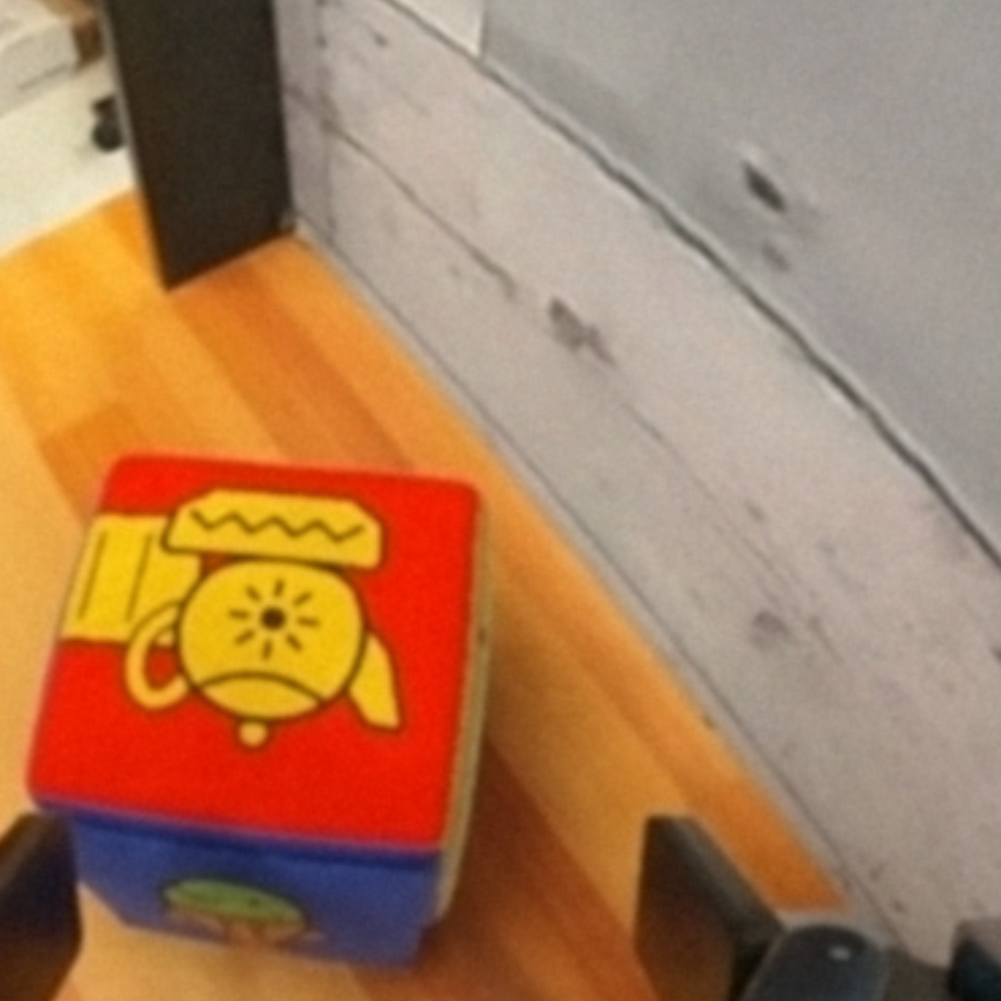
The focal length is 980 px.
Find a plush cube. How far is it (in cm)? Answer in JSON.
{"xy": [226, 652], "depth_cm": 17.0}
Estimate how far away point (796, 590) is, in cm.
18.3
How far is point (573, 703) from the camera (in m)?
0.248
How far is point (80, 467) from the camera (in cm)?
28.2
